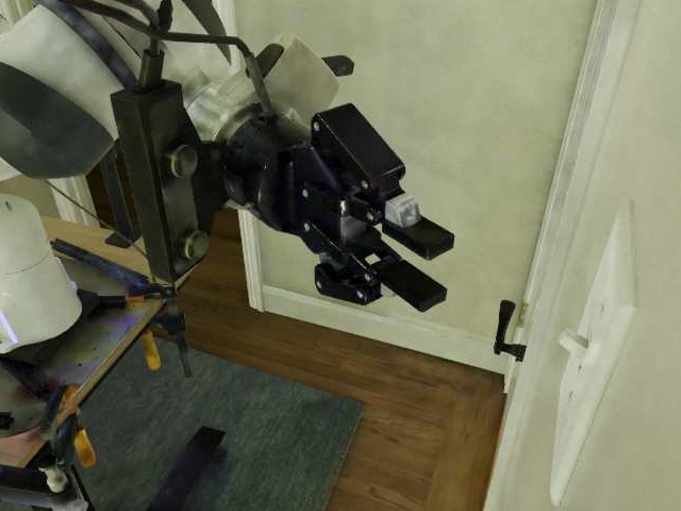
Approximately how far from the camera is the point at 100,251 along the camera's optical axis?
1.31 meters

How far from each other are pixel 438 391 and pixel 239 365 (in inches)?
27.12

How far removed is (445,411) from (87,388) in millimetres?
1199

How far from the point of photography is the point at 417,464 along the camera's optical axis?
173.1 cm

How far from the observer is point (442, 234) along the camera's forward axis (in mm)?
319

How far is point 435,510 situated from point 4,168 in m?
1.35

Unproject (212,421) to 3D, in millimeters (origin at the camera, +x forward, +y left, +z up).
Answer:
(1856, 404, -522)

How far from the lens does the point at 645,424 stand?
0.16 m

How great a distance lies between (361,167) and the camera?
12.72 inches

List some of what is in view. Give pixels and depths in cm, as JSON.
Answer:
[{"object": "light switch toggle", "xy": [569, 336], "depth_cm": 26.7}]

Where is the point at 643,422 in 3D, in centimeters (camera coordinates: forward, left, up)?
(16.3, -8.6, -4.7)

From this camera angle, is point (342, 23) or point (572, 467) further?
point (342, 23)

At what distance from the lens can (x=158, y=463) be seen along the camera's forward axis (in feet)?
5.69

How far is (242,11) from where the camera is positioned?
63.62 inches

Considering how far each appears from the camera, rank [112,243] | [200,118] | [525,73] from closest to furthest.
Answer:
[200,118] < [112,243] < [525,73]

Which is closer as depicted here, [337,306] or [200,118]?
[200,118]

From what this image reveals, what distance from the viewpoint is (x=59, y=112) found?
0.38 m

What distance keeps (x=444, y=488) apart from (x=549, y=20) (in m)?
1.27
